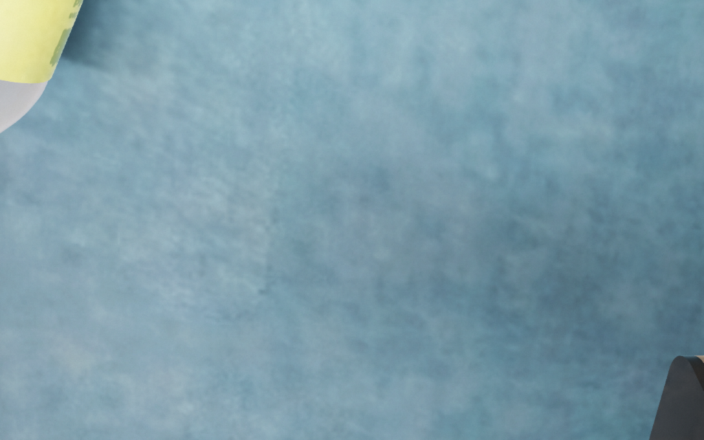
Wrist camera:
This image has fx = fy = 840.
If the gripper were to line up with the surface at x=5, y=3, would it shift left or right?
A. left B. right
A
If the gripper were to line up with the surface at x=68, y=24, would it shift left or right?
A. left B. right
A
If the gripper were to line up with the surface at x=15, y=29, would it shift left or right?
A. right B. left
B
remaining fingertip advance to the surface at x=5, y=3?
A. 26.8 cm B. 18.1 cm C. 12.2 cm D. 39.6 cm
C
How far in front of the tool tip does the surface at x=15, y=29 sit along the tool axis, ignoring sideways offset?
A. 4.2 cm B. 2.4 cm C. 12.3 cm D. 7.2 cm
C
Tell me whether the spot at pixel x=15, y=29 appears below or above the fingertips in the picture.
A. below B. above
B
